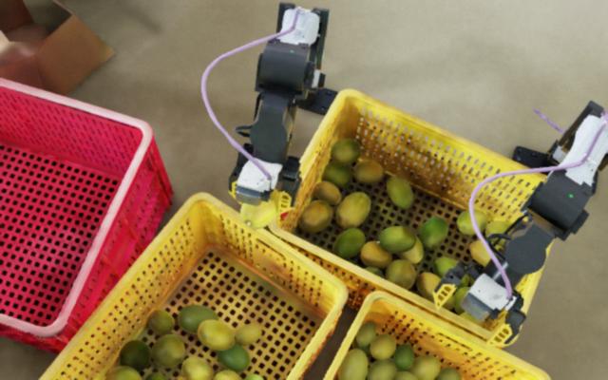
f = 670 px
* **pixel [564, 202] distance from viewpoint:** 3.3 ft
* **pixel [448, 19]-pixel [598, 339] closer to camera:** pixel [598, 339]
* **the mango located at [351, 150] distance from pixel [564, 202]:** 1.9 ft
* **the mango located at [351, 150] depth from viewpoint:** 4.8 ft
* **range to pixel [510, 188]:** 4.5 ft
